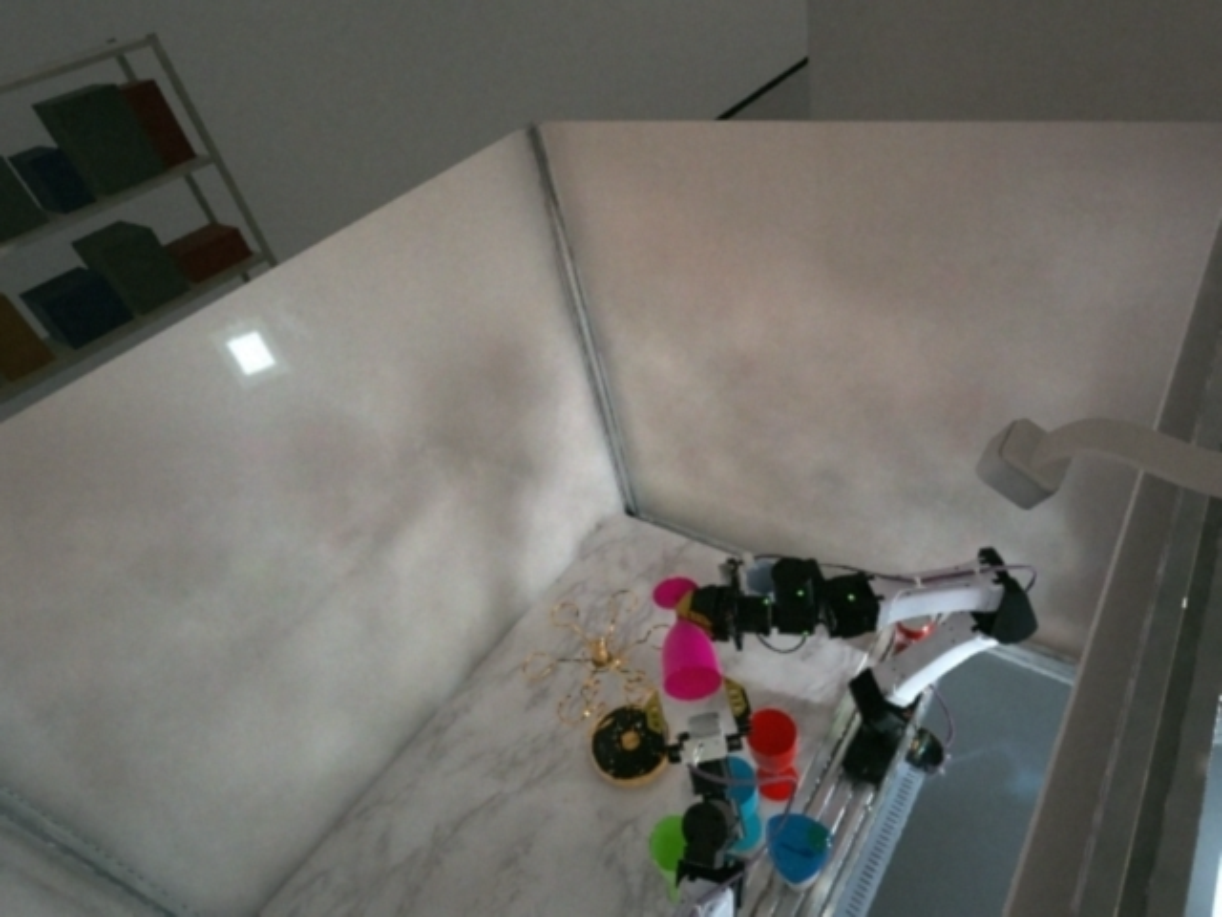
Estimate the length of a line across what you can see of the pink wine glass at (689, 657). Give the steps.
Actual span ≈ 11.5 cm
Edges: (686, 619), (694, 701)
Span in pixels = √((694 − 686)² + (701 − 619)²) = 82 px
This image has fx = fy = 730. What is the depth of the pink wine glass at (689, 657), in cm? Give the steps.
Distance = focal length × actual span ÷ span in pixels = 730 × 11.5 ÷ 82 = 102.4 cm
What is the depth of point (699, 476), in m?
1.708
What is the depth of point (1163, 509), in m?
0.425
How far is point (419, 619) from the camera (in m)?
1.437
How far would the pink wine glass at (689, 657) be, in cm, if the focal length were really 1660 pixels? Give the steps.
Distance = focal length × actual span ÷ span in pixels = 1660 × 11.5 ÷ 82 = 232.8 cm
